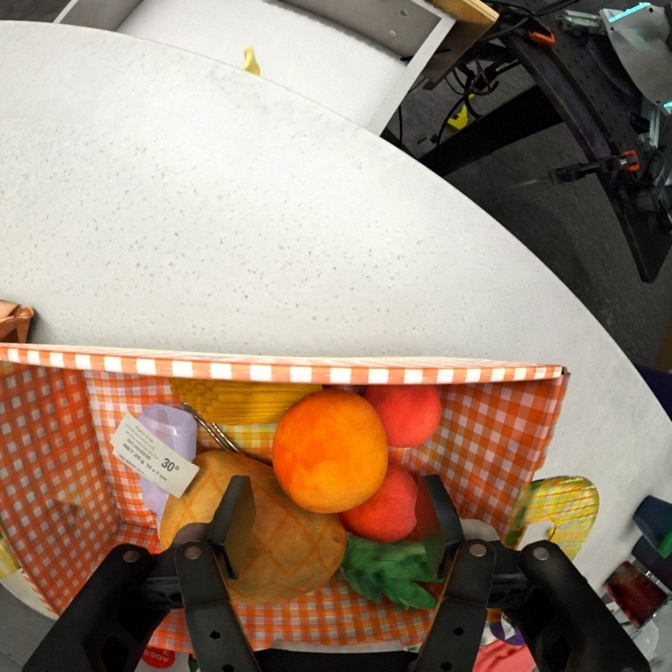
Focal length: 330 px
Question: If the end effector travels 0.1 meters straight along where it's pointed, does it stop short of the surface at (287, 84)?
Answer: yes

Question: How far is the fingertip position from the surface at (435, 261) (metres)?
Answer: 0.138 meters

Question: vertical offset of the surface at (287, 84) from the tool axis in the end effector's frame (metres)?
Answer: up by 0.289 meters

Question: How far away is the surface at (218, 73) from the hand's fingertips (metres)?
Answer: 0.229 meters

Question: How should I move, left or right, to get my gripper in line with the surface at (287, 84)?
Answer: left

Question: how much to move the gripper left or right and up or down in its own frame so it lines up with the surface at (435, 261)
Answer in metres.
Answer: right by 0.059 meters, up by 0.088 meters

